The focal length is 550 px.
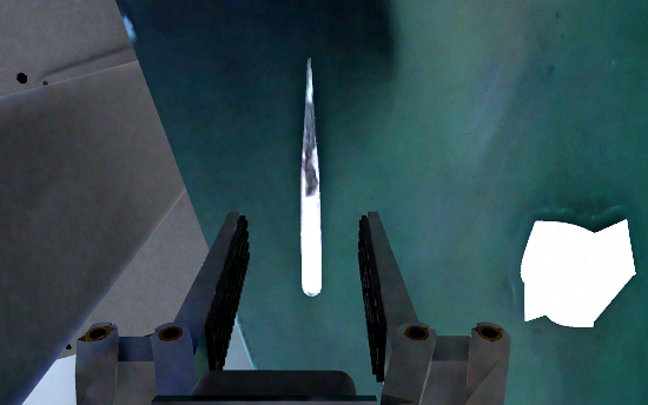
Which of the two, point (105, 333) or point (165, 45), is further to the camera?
point (165, 45)

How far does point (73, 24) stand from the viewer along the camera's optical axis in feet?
2.047

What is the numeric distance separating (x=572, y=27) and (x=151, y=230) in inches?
13.19

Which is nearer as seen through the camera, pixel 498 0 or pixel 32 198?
pixel 498 0

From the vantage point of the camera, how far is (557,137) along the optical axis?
0.277m

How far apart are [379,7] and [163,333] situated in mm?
185

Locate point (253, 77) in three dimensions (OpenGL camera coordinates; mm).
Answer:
(-34, 61, -267)

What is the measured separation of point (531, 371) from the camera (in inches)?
12.76

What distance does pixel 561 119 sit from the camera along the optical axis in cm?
27.4

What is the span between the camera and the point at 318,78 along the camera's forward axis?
26.8 cm

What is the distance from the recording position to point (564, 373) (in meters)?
0.325

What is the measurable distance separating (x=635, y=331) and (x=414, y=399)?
0.257 metres

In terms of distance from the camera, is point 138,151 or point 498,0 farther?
point 138,151

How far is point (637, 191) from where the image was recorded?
0.941ft

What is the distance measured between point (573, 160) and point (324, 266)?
0.463 feet

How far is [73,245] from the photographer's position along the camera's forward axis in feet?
1.076

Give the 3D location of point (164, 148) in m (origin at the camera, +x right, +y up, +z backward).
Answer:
(-0.153, 0.051, -0.524)
